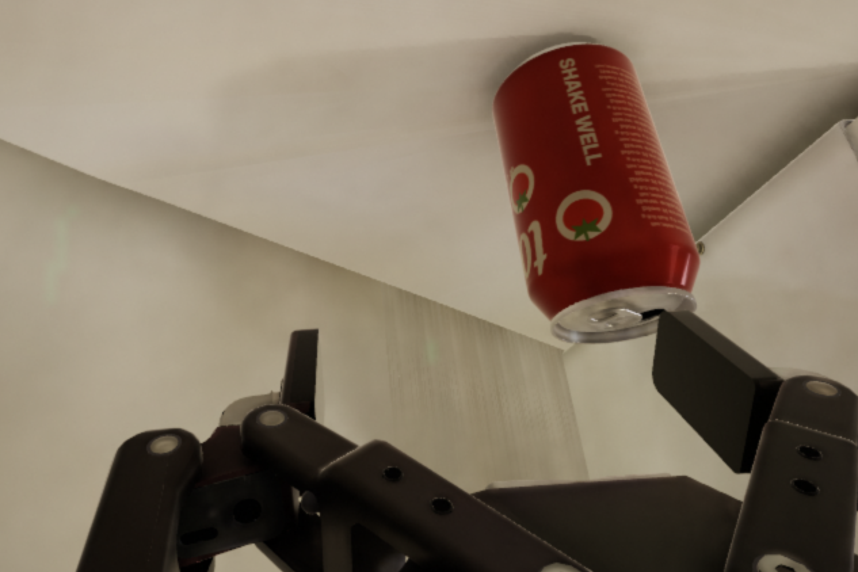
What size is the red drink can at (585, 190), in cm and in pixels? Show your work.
Physical span ≈ 13.0 cm
Opposite edges: (539, 51), (634, 338)
Span in pixels = √((634 - 539)² + (338 - 51)²) = 302 px
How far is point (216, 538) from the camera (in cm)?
10.9
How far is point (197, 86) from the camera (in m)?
0.29
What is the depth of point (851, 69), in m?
0.31
